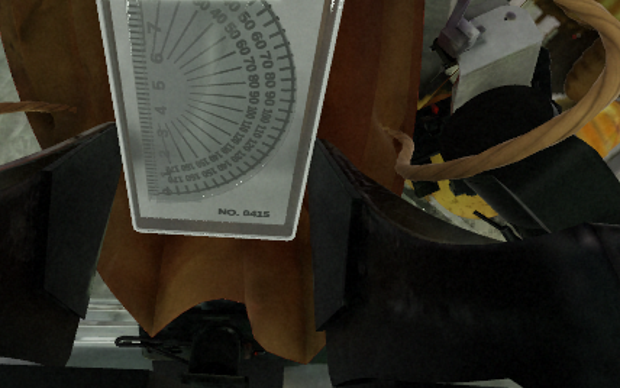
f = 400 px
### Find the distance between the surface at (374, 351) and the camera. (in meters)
0.086 meters

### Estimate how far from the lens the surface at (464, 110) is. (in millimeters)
238 millimeters

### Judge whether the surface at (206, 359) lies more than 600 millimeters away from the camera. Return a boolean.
false

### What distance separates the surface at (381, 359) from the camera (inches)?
3.3 inches

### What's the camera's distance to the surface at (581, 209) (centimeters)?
20.5 centimeters

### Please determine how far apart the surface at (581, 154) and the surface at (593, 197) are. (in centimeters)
2.7 centimeters

